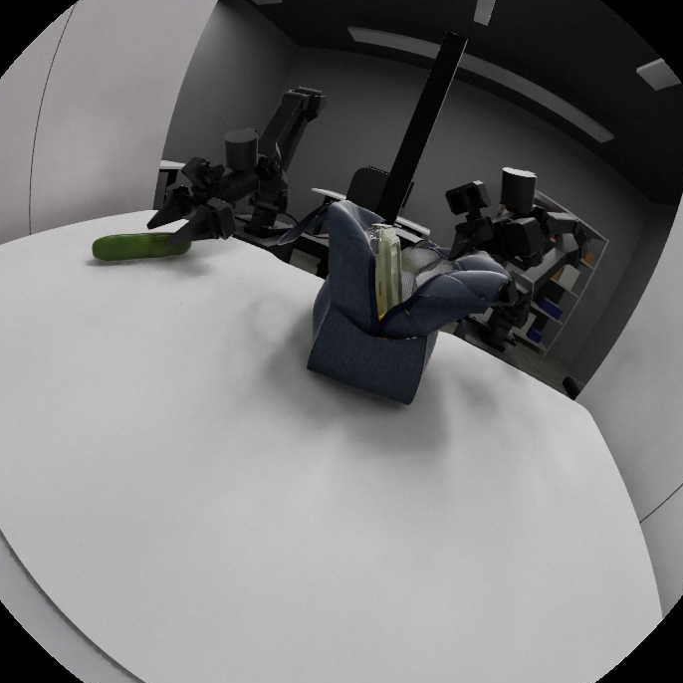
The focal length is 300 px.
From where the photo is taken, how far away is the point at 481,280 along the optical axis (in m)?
0.24

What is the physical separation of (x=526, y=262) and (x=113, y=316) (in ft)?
1.74

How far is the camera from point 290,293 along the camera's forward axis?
0.45 meters

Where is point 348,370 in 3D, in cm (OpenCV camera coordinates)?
(0.7, 2.8, 28.5)

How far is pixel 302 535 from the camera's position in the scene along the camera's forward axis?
16.2cm

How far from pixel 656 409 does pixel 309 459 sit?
61.0 centimetres

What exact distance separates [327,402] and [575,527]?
327 millimetres

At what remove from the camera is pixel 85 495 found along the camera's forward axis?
0.386 feet

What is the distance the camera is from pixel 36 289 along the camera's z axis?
23.1 centimetres

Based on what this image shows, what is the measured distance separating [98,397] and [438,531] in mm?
292

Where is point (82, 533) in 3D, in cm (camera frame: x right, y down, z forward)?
(-15.2, 11.3, 9.8)

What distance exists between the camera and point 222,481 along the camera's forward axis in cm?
17.4

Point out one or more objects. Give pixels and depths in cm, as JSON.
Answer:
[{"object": "dark blue lunch bag", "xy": [343, 295], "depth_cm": 25.2}, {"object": "green cucumber", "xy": [123, 245], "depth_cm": 34.0}]

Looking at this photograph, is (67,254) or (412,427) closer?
(412,427)

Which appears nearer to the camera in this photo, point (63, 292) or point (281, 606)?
point (281, 606)

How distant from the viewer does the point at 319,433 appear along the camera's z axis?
24.2cm

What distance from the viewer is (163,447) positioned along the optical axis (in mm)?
175

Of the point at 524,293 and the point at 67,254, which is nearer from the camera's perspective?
the point at 67,254
